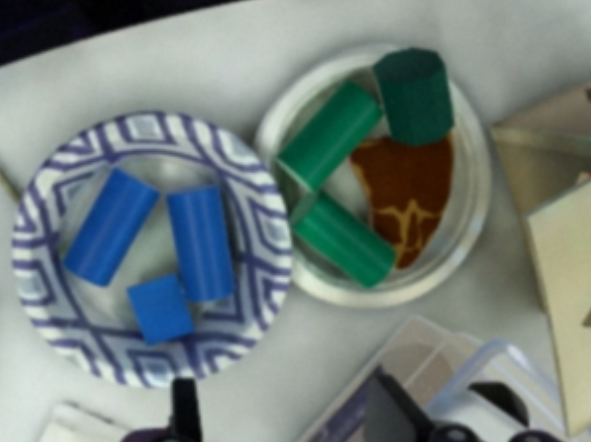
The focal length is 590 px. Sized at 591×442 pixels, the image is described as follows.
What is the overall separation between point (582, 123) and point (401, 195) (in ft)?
0.38

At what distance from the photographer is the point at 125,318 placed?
0.33 metres

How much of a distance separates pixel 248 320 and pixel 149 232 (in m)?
0.08

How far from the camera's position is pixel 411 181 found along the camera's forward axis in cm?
34.4

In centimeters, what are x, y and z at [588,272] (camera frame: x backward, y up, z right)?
(-24.8, -1.9, 13.5)

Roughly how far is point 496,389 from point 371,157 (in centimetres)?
17.0

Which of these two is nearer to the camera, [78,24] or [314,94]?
[314,94]

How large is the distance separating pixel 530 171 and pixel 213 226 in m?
0.19

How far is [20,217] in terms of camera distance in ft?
0.89

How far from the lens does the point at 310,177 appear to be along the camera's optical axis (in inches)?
12.30

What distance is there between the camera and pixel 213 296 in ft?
1.02

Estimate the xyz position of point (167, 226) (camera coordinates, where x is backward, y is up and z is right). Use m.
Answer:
(-0.331, -0.003, -0.073)

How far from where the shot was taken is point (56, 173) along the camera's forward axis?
274 mm

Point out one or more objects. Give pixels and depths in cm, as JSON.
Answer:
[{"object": "green cylinder", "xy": [352, 115], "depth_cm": 31.3}]

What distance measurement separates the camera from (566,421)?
0.27 meters

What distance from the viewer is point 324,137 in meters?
0.31

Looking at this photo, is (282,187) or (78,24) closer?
(282,187)
